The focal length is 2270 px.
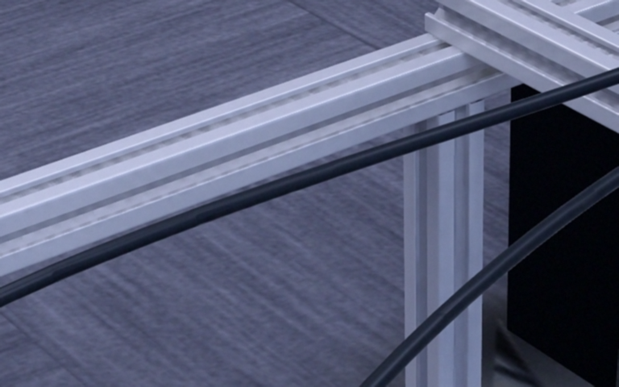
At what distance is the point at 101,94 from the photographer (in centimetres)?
202.8

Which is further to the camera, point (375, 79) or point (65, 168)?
point (375, 79)

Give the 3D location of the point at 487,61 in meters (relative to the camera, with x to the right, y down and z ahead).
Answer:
(0.058, -0.043, 0.733)

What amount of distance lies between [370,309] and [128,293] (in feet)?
0.612

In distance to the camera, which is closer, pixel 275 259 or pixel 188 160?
pixel 188 160

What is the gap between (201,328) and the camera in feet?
5.524

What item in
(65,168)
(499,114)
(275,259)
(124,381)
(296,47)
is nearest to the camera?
(499,114)

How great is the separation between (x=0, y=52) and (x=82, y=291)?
1.454 ft

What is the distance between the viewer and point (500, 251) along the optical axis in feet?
5.803

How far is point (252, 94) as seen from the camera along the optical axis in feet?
2.363

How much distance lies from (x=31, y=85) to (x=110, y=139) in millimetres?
135

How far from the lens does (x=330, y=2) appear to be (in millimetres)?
2188

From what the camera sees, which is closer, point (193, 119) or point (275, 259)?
point (193, 119)

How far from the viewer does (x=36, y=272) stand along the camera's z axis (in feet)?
1.657

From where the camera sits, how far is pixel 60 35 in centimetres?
214.1

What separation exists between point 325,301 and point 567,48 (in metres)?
1.024

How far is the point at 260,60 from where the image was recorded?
2080 millimetres

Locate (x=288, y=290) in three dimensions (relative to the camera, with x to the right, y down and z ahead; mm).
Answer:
(-16, 74, 1727)

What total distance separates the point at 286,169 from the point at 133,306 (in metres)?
1.009

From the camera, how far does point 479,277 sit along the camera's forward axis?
488 millimetres

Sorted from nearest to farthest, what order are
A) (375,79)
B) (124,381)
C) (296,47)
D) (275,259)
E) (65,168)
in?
(65,168), (375,79), (124,381), (275,259), (296,47)

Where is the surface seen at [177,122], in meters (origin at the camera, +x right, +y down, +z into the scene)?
(-0.041, -0.022, 0.705)

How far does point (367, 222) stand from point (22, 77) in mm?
416
